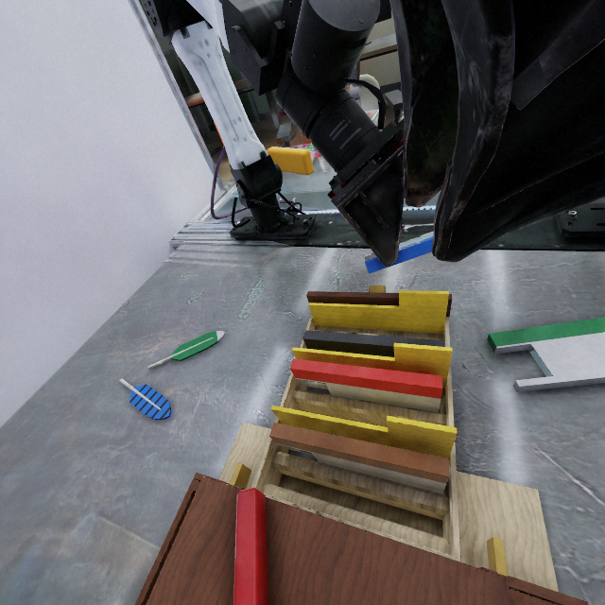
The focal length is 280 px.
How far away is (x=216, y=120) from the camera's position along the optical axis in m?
0.49

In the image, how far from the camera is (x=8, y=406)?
0.49 m

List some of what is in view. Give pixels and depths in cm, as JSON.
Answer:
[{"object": "green white slab", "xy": [579, 358], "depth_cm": 28.9}, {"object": "blue grey slab", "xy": [423, 243], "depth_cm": 27.5}, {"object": "green feather", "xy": [195, 346], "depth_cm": 45.9}, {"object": "blue feather", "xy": [144, 393], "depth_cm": 41.9}, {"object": "thin rectangular block", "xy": [393, 466], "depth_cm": 21.2}]

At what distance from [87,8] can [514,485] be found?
1.01 m

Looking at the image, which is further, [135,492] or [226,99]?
[226,99]

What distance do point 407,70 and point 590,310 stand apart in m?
0.39

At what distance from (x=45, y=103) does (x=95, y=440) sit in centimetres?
59.2

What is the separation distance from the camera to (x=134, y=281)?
68.8 cm

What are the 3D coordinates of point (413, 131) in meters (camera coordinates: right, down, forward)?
(0.048, -0.073, 0.122)

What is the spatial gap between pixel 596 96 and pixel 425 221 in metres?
0.49

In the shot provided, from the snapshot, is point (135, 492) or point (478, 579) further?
point (135, 492)

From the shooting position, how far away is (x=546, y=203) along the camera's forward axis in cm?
10.4

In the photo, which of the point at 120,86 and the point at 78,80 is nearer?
the point at 78,80

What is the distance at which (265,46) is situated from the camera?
26.8 centimetres

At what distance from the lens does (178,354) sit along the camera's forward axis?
17.97 inches

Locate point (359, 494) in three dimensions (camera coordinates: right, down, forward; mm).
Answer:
(51, 171, 252)

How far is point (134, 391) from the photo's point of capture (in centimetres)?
42.5

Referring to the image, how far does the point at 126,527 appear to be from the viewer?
11.94 inches
